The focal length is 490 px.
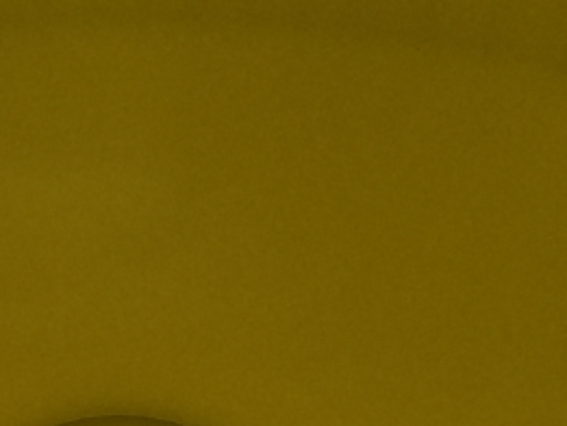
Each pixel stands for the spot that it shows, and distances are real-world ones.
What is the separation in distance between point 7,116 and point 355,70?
0.115 ft

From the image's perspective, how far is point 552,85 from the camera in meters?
0.04

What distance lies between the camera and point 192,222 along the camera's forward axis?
61 millimetres

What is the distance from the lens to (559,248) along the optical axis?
0.125ft

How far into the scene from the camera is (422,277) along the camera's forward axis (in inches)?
1.92

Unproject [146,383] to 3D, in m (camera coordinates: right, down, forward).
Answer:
(-0.023, 0.028, 0.075)

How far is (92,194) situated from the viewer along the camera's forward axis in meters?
0.06

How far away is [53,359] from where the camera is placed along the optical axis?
66mm

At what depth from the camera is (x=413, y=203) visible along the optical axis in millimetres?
48

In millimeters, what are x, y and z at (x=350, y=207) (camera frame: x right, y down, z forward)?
(5, 0, 53)

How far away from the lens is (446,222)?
0.05m

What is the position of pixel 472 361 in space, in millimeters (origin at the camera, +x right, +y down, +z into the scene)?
(14, 12, 45)

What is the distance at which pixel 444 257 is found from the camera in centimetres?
4.7

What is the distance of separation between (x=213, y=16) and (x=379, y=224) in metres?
0.03
